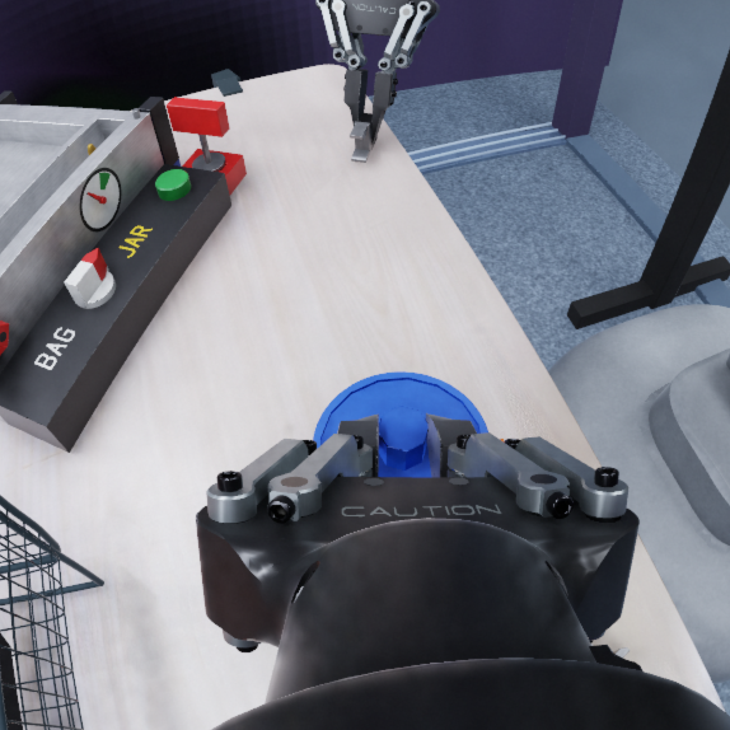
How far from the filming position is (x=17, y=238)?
311 millimetres

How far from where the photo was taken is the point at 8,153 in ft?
1.330

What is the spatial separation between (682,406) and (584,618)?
665 mm

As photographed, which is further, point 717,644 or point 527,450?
point 717,644

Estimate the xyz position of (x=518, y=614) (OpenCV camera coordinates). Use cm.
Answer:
(1.8, 3.0, 6.6)

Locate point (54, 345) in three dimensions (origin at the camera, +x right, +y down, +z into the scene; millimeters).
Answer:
(-182, -11, 323)

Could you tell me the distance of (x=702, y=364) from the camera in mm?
709

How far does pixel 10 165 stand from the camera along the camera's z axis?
39.4cm

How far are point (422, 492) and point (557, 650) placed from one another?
0.240 ft

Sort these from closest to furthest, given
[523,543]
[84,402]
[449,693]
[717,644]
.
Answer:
[449,693], [523,543], [84,402], [717,644]

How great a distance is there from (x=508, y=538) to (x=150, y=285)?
32.0 cm

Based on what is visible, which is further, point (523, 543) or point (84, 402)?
point (84, 402)

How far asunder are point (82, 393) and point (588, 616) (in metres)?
0.295

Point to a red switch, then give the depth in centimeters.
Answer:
(188, 108), 38.5 centimeters

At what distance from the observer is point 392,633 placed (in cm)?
6.3

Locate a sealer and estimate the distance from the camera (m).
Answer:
(118, 229), 0.378 m

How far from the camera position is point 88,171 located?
34.4cm

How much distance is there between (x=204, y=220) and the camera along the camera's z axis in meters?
0.400

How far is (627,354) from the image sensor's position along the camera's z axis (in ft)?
2.672
